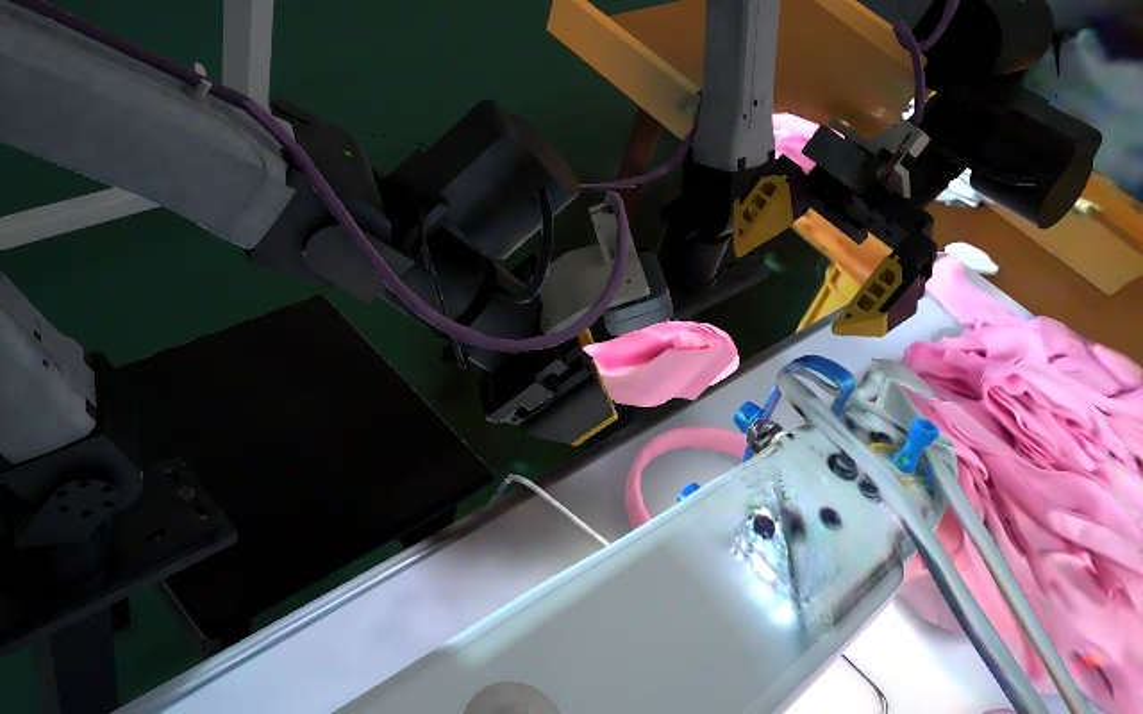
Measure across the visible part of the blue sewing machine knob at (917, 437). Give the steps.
Real size ≈ 3.2 cm
Edge pixels: (896, 467), (930, 421)
Size in the image = √((930 - 896)² + (467 - 421)²) = 57 px
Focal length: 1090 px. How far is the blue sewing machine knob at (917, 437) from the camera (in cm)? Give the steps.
Distance from the camera = focal length × real size / size in the image = 1090 × 3.2 / 57 = 61.2 cm
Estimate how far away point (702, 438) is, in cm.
92.9
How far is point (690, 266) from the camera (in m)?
1.043
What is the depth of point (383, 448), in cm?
124.9
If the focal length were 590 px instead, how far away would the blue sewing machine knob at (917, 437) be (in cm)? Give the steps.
Distance from the camera = focal length × real size / size in the image = 590 × 3.2 / 57 = 33.1 cm
